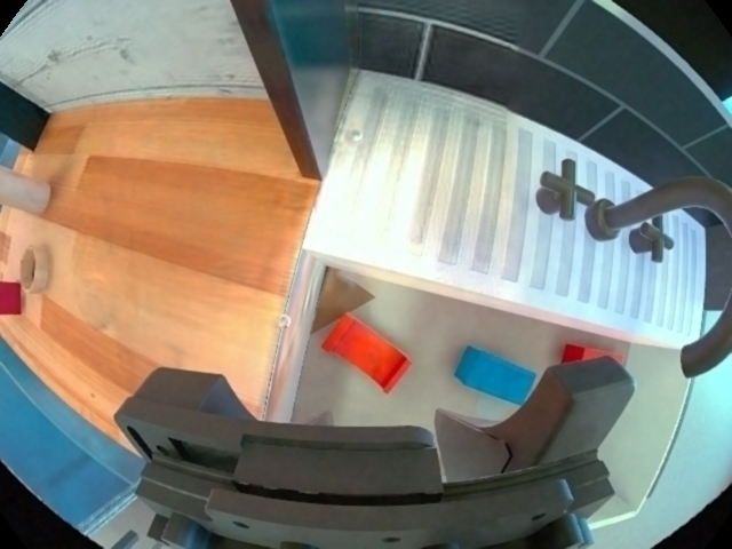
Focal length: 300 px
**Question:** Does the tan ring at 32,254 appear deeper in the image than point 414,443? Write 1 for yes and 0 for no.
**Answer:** 1

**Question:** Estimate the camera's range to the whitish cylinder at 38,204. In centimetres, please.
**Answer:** About 13.9 centimetres

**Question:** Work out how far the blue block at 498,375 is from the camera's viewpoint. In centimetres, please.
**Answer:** About 20.5 centimetres

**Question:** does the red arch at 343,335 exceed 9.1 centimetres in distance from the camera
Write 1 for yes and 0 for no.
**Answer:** 1

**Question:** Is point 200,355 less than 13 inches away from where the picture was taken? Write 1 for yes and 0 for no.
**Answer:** 1

